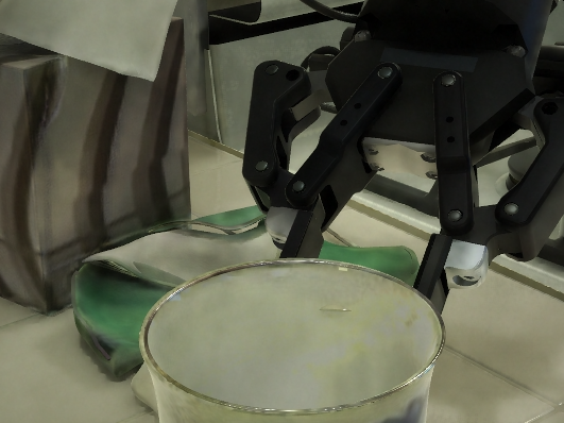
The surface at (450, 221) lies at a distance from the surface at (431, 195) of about 31cm.
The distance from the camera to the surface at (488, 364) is 51cm.
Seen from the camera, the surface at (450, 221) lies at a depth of 39cm.
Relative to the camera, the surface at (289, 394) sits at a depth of 39cm.
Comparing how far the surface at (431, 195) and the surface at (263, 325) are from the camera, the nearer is the surface at (263, 325).
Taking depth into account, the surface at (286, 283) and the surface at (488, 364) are 17cm apart.
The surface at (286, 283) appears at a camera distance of 38cm.
